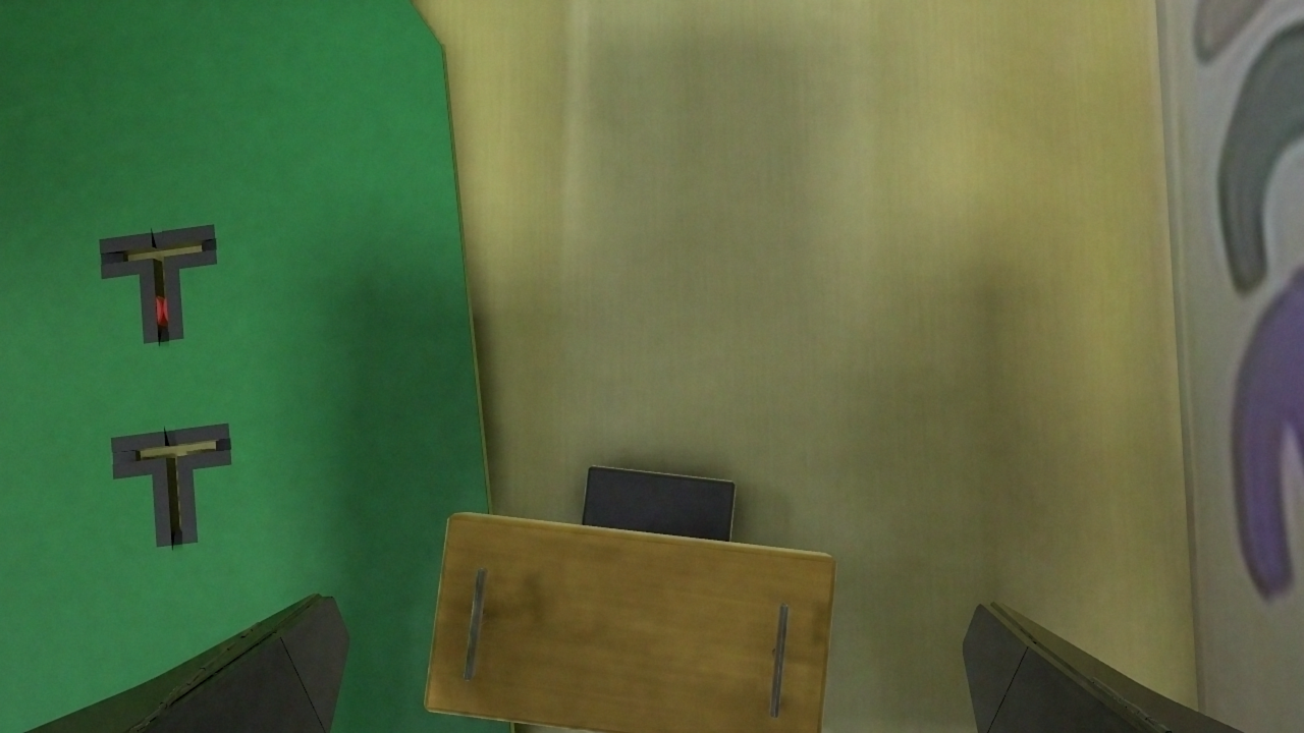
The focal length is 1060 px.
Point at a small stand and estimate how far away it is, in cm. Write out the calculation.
Position in the image: (595, 610)
Edge pixels: (439, 581), (832, 625)
Apparent size = √((832 − 439)² + (625 − 581)²) = 395 px
True size ≈ 6.0 cm
Distance from the camera = focal length × true size / apparent size = 1060 × 6.0 / 395 = 16.1 cm
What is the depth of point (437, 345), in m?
0.23
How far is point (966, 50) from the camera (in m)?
0.23
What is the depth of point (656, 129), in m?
0.23
